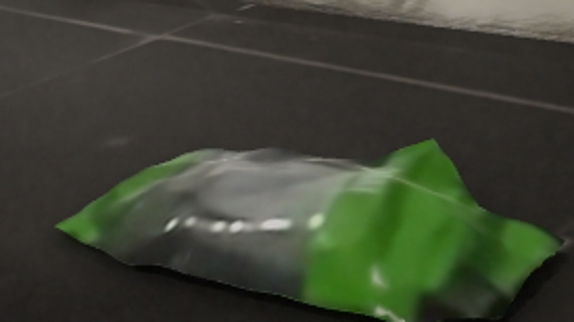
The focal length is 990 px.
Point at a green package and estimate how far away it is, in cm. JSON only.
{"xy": [449, 254], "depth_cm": 36.0}
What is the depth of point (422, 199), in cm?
38.0
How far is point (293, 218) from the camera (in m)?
0.387
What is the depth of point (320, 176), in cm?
40.4
